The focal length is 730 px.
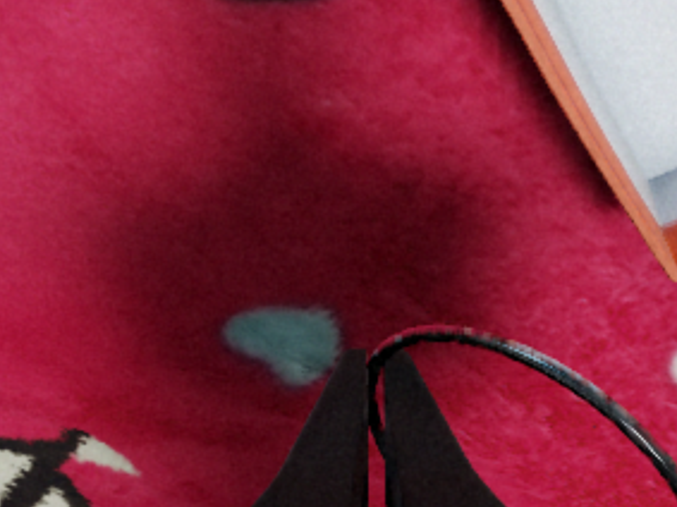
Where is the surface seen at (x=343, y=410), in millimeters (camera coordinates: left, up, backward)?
(-1, -18, -87)

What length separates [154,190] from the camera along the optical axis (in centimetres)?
17.8

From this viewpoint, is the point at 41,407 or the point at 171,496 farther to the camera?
the point at 171,496

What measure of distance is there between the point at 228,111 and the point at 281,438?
0.107m

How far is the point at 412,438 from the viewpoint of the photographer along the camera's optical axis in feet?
0.261

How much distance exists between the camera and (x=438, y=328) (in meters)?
0.089

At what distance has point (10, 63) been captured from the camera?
16.5cm

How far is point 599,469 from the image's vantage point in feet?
0.707

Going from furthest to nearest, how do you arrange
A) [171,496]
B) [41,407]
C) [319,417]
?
[171,496] > [41,407] > [319,417]

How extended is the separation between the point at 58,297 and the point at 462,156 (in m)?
0.115

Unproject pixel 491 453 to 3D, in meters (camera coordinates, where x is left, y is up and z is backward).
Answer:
(-0.045, -0.057, -0.217)

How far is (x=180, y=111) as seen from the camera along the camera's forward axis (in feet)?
0.544

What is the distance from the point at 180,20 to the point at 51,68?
0.033 m

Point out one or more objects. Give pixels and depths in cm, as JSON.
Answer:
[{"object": "thin dark hoop", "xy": [582, 388], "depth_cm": 7.8}]

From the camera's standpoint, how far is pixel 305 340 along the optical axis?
200mm

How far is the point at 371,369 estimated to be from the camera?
103mm

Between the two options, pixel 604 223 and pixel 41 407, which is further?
pixel 41 407
